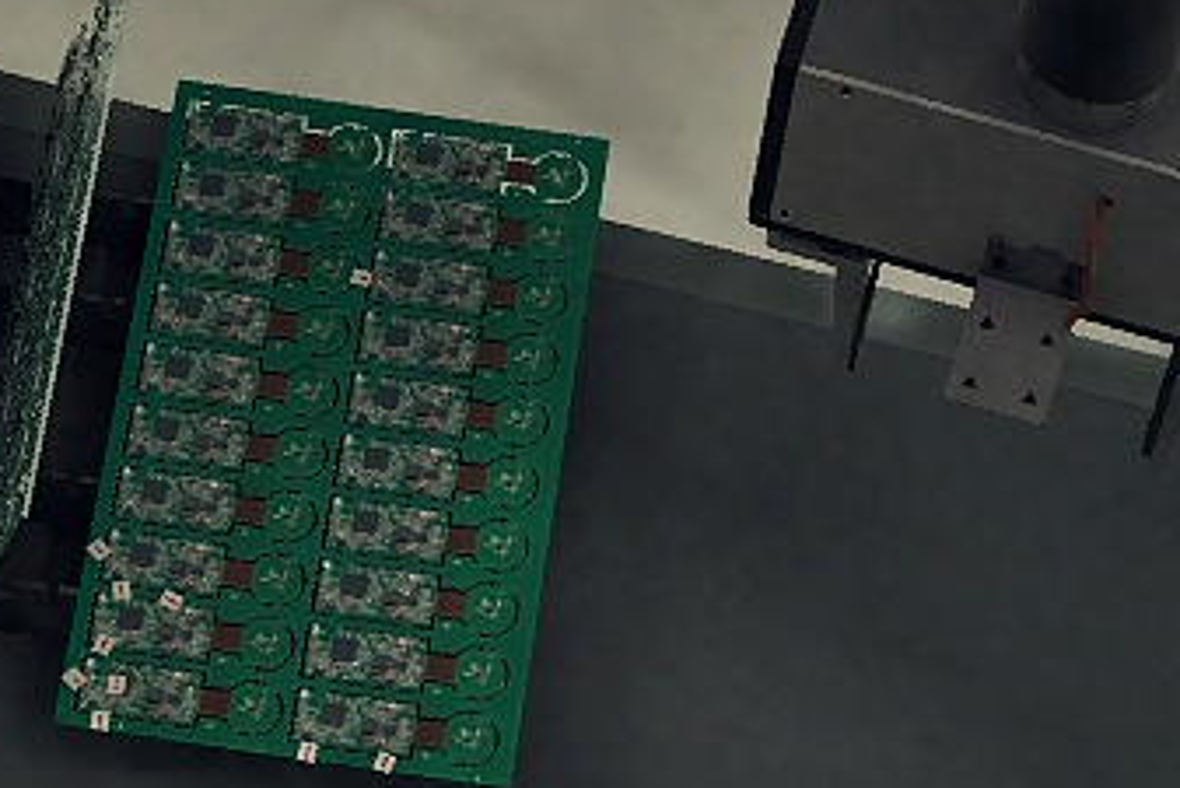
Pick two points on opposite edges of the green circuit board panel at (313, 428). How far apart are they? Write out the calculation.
Physical size ≈ 13.4 cm
Opposite edges: (116, 398), (559, 467)
Apparent size = √((559 - 116)² + (467 - 398)²) = 448 px
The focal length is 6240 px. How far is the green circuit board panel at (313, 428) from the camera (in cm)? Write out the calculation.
Depth = focal length · physical size / apparent size = 6240 · 13.4 / 448 = 186.6 cm
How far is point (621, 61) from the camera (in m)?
2.154
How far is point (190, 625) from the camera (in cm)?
182.7
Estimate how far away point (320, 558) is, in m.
1.871
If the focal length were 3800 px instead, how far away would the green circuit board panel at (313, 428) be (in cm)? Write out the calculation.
Depth = focal length · physical size / apparent size = 3800 · 13.4 / 448 = 113.7 cm
